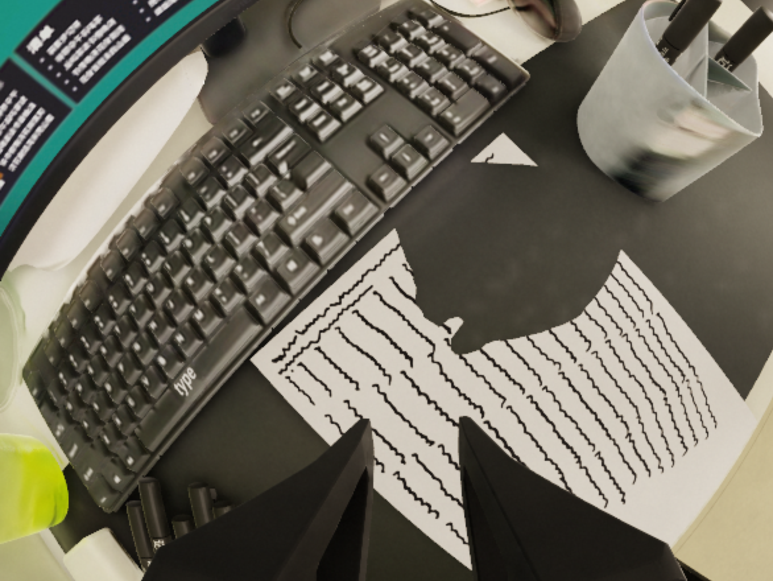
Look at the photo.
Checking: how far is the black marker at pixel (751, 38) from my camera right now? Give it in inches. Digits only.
5.4
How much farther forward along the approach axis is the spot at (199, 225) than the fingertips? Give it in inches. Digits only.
4.9
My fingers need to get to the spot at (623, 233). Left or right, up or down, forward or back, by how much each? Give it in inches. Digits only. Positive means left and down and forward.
-5.4, -1.2, +5.6
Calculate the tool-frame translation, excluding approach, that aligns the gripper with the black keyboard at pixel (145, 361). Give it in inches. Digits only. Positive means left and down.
+6.5, +1.3
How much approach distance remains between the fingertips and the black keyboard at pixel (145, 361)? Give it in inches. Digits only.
3.2
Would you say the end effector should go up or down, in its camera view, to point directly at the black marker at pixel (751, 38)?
up
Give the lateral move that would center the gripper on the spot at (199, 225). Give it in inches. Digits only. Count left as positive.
+5.2
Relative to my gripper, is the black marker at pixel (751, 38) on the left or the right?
right
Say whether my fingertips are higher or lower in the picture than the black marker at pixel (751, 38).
lower
